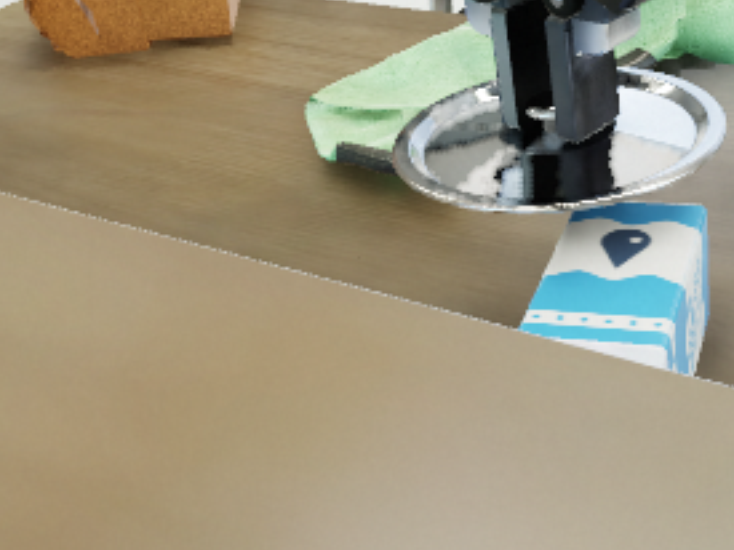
Q: Pixel column 342, row 268 — depth?
A: about 46.8 cm
Q: The silver pot lid at pixel column 505, row 166 — depth?
A: about 38.3 cm
Q: Pixel column 193, row 113 — depth?
A: about 60.8 cm
Q: Pixel column 652, row 161 — depth?
A: about 37.5 cm
Q: Pixel column 116, row 193 — depth?
A: about 54.6 cm
Q: Pixel column 495, row 361 — depth?
A: about 17.9 cm
